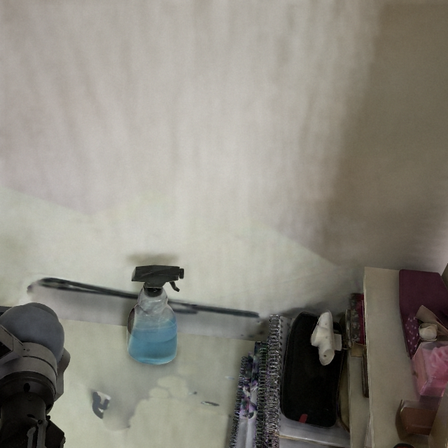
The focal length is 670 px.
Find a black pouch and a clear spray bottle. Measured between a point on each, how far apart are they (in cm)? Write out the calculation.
Black pouch: pixel (304, 390), depth ≈ 111.4 cm
Clear spray bottle: pixel (150, 330), depth ≈ 118.7 cm
Offset in the image plane ≈ 28.0 cm
Depth offset = 118.7 − 111.4 = 7.3 cm
Straight-line distance = √(offset in the image plane² + depth offset²) = √(28.0² + 7.3²) = 28.9 cm
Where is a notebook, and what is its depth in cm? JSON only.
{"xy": [263, 444], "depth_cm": 112.5}
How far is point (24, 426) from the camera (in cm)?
72.1
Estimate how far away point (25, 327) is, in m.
0.840
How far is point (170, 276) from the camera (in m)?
1.106
